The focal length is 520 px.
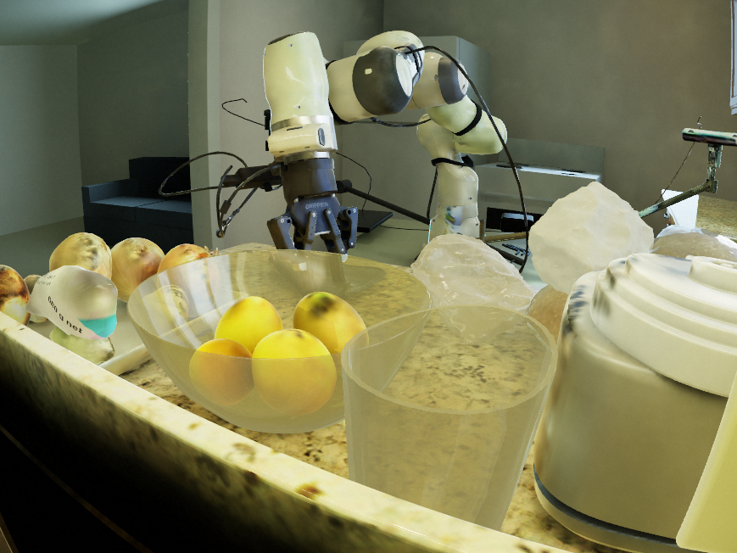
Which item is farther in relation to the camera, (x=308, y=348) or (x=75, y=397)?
(x=308, y=348)

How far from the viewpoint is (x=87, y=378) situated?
0.28m

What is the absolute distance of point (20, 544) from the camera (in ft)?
1.86

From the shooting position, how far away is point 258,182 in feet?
2.39

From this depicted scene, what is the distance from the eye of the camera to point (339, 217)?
2.442ft

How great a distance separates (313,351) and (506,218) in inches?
61.26

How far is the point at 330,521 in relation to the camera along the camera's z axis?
0.20m

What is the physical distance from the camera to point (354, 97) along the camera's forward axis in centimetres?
69.8

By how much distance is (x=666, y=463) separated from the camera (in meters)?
0.24

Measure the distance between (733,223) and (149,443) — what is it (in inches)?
79.24

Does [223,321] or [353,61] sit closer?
[223,321]

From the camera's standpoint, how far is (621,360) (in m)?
0.26

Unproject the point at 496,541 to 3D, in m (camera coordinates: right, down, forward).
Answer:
(0.048, 0.098, 0.173)

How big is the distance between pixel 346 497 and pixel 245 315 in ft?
0.89

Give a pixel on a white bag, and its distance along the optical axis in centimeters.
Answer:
(84, 318), 46.0 centimeters

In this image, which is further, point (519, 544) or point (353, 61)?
point (353, 61)

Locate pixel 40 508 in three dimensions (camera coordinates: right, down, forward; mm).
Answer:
(-339, 238, 426)
